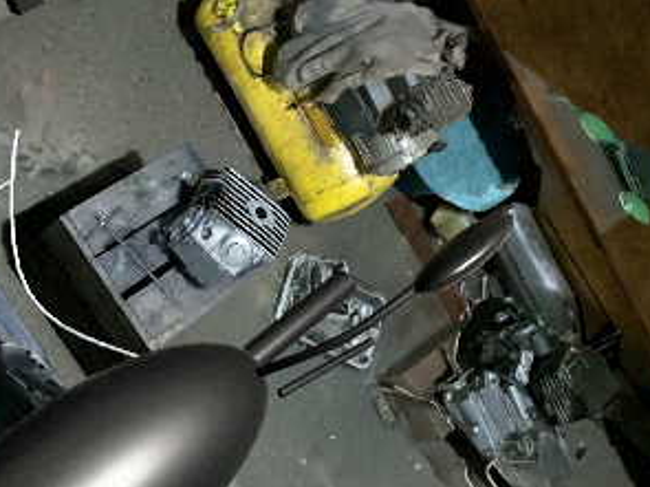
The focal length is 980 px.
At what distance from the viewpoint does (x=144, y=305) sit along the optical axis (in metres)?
1.659

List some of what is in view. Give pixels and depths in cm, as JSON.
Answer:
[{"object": "gray cloth rag", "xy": [413, 47], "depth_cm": 177.2}, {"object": "yellow air compressor tank", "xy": [353, 150], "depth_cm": 201.8}, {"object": "motorcycle engine", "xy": [488, 408], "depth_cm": 212.9}]

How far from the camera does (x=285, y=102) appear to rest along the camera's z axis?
201.9 centimetres

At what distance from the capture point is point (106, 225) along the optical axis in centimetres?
165.0

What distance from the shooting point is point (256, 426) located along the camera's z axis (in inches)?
36.01

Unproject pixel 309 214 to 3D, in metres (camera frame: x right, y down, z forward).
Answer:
(-0.032, -0.061, 2.093)

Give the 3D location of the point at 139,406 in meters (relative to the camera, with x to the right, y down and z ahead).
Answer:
(-0.157, 0.139, 0.840)

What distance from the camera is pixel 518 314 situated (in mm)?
2198

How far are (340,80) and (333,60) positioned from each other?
40mm

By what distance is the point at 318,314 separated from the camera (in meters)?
0.999

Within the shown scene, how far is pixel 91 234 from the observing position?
1633mm

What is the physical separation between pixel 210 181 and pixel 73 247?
252 millimetres

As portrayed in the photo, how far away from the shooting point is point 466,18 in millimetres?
2723
